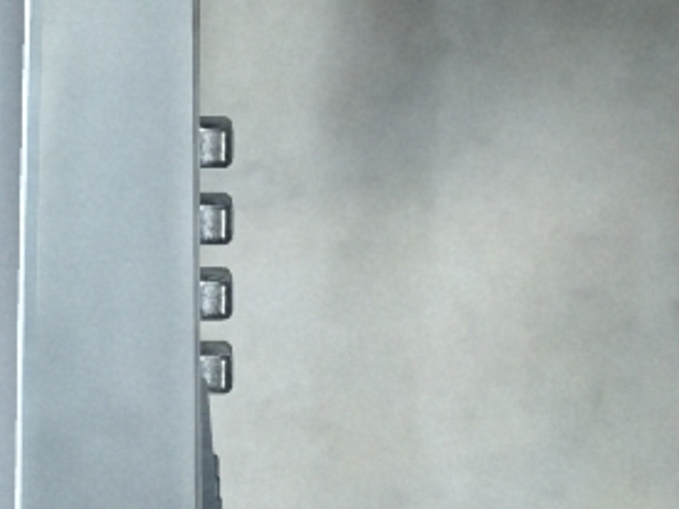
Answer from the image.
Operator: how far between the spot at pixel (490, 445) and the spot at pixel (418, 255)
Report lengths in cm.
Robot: 11.4
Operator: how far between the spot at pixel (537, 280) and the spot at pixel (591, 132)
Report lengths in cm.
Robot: 8.3
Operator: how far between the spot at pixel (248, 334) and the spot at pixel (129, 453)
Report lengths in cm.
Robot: 90.2
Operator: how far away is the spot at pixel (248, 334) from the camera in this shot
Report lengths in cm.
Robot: 99.5
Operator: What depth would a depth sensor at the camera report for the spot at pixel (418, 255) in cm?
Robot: 99.1
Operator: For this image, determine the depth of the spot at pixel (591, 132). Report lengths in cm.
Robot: 98.0
